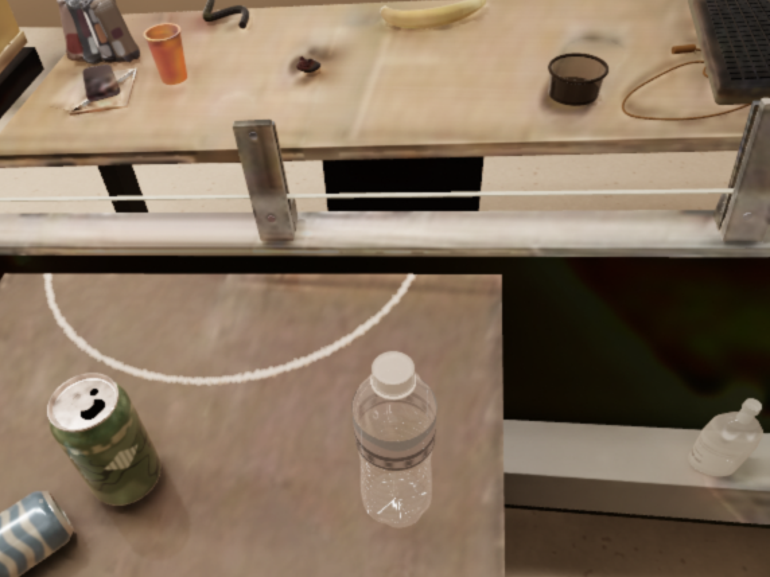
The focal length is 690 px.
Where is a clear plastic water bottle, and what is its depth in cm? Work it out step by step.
Pixel: (397, 480)
Endpoints: (358, 451), (433, 449)
Apparent span = sqrt((433 - 358)^2 + (451 - 449)^2) = 75 px
True span ≈ 5.6 cm
Distance from the camera = focal length * true span / apparent span = 690 * 5.6 / 75 = 51.5 cm
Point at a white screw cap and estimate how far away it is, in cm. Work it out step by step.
Pixel: (388, 371)
Endpoints: (393, 351), (393, 396)
Apparent span = 396 - 351 = 45 px
True span ≈ 3.2 cm
Distance from the camera = focal length * true span / apparent span = 690 * 3.2 / 45 = 49.1 cm
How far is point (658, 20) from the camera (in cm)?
132.5
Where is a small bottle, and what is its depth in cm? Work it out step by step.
Pixel: (737, 431)
Endpoints: (710, 420), (749, 455)
Apparent span = sqrt((749 - 710)^2 + (455 - 420)^2) = 52 px
True span ≈ 7.8 cm
Distance from the camera = focal length * true span / apparent span = 690 * 7.8 / 52 = 103.5 cm
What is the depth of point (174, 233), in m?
0.940
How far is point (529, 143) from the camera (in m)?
1.094
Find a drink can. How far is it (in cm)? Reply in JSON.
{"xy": [0, 546], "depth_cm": 55.4}
